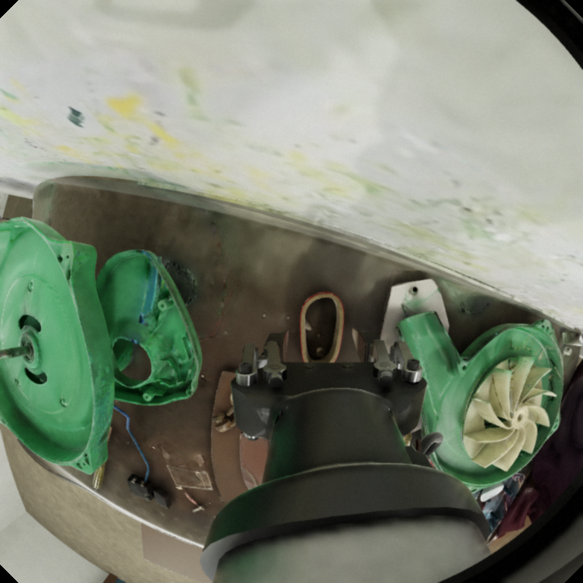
Query: Depth reading at the black switch located at <142, 486>? I need it in cm. Digits only.
Result: 26
Query: In terms of depth, which comes first from the camera: the cream fan impeller located at <493, 398> or the spot at pixel <161, 483>?
Result: cream fan impeller located at <493, 398>
Query: depth of the clear plastic scrap located at <201, 482>
I need it in cm. Digits only.
Result: 27
Query: What is the direct line distance between the cream fan impeller located at <493, 398> and the clear plastic scrap located at <201, 482>? I need it in cm. Digits only.
Result: 35
Query: Which object lies further away from the lens, the spot at pixel <162, 235> or the spot at pixel <284, 467>?
Result: spot at pixel <162, 235>
Query: Compare the depth of the spot at pixel <137, 231> and the spot at pixel <445, 235>. Which is farther?
Result: spot at pixel <137, 231>
Query: Depth of the spot at pixel <245, 355> from the viewer? I need it in cm. Digits only.
Result: 14
Query: Tell me if the spot at pixel <350, 274> is nearer to the camera than 50 cm.
Result: yes
